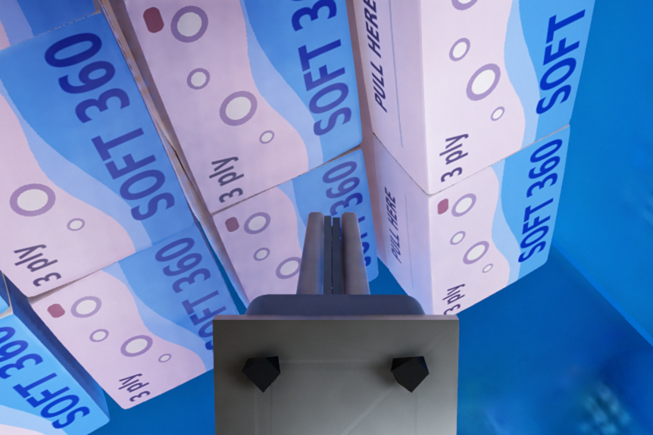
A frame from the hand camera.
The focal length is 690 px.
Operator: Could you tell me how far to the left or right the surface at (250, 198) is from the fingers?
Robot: Probably 4.1 cm to the left.
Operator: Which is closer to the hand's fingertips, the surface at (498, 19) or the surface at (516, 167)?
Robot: Nearer: the surface at (498, 19)
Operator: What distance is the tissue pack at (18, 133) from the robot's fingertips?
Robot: About 14.6 cm straight-line.
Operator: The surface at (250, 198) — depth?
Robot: 34.6 cm, roughly.
